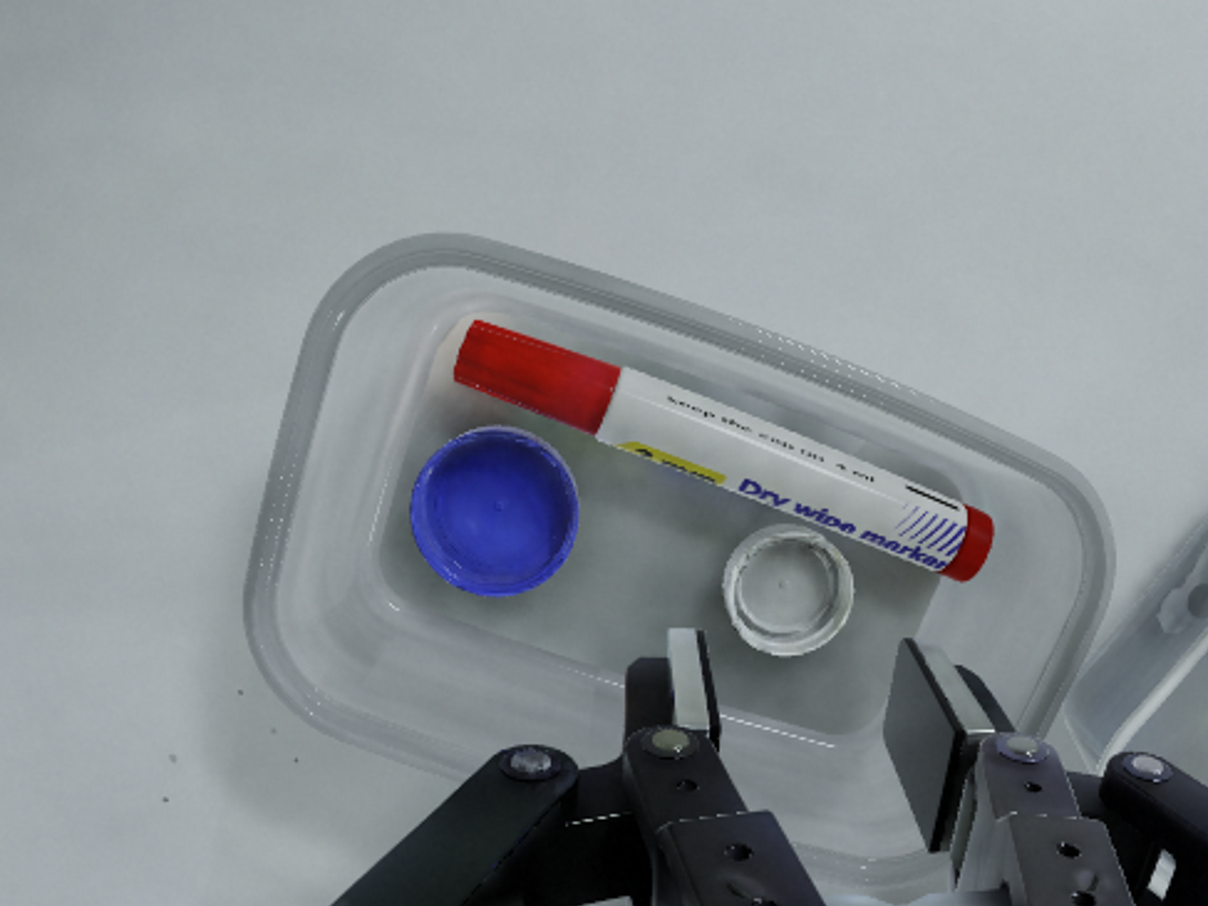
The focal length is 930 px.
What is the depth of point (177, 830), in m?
0.255
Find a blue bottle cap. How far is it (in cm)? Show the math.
Location: (504, 480)
Opposite edges: (409, 510), (577, 510)
Apparent span = 577 - 409 = 168 px
Physical span ≈ 4.0 cm
Distance = focal length × physical span / apparent span = 930 × 4.0 / 168 = 22.1 cm
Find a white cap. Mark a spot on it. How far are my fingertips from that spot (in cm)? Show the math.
Where the fingertips would meet: pixel (796, 679), depth ≈ 16.8 cm
White cap: pixel (812, 587), depth ≈ 23.6 cm
Ahead = object depth - fingertip depth = 23.6 - 16.8 = 6.8 cm
Right of the fingertips ≈ 1.4 cm
Down from the fingertips ≈ -1.6 cm
Straight-line distance = √(ahead² + right² + down²) = √(6.8² + 1.4² + (-1.6)²) = 7.1 cm
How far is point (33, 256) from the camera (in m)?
0.204
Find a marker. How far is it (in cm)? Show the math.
Location: (891, 505)
Opposite edges: (785, 511), (813, 440)
Apparent span = √((813 - 785)² + (511 - 440)²) = 76 px
Physical span ≈ 1.8 cm
Distance = focal length × physical span / apparent span = 930 × 1.8 / 76 = 22.0 cm
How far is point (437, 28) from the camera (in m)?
0.195
